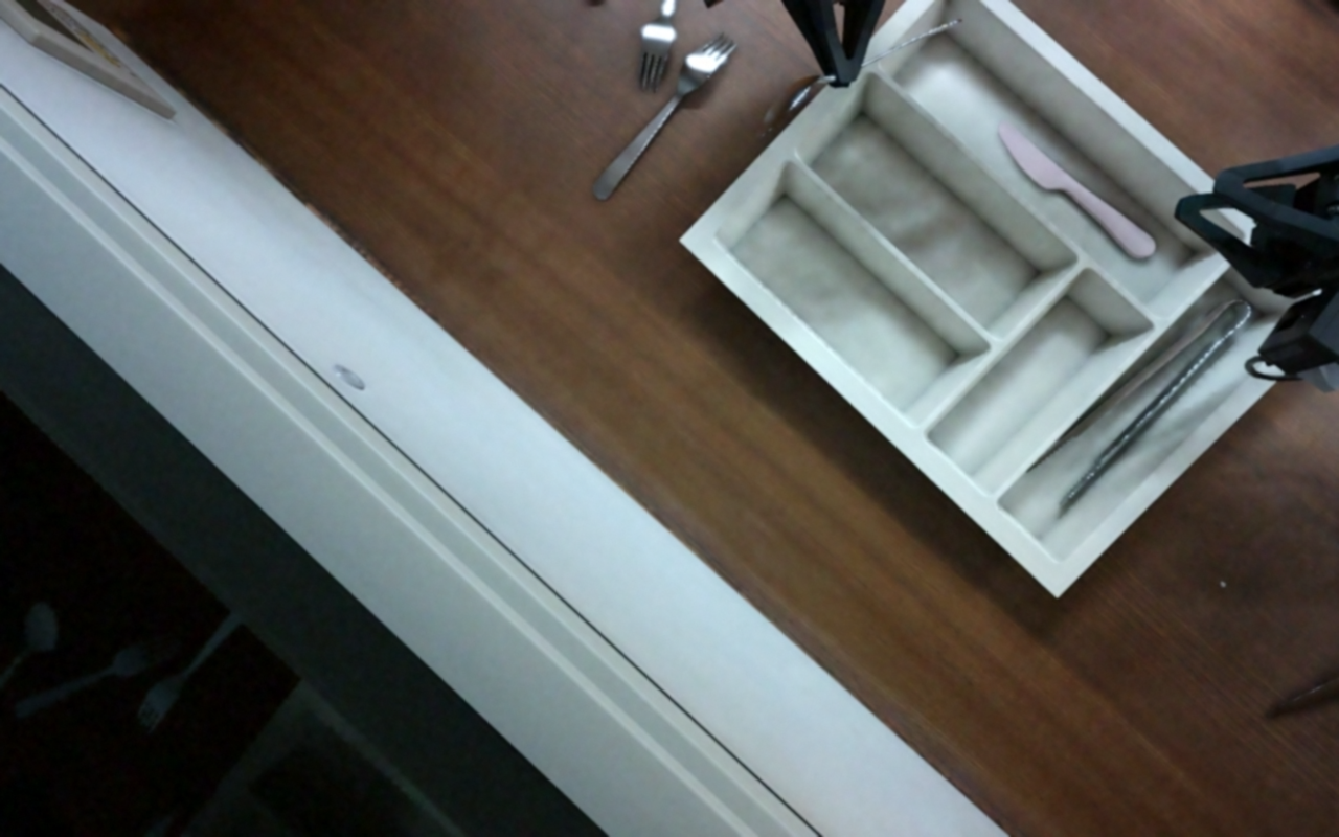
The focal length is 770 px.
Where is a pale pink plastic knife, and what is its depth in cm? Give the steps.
Location: (1140, 246)
Edges: (998, 132), (1149, 255)
Size in pixels = sqrt((1149 - 998)**2 + (255 - 132)**2) = 195 px
True size ~ 16.9 cm
Distance from the camera = focal length * true size / size in pixels = 770 * 16.9 / 195 = 66.7 cm
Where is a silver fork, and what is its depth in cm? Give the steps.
Location: (698, 62)
Edges: (592, 191), (725, 36)
Size in pixels = sqrt((725 - 592)**2 + (191 - 36)**2) = 204 px
True size ~ 18.6 cm
Distance from the camera = focal length * true size / size in pixels = 770 * 18.6 / 204 = 70.2 cm
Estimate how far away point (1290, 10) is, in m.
0.676
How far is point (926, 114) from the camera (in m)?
0.652
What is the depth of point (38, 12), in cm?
54.0
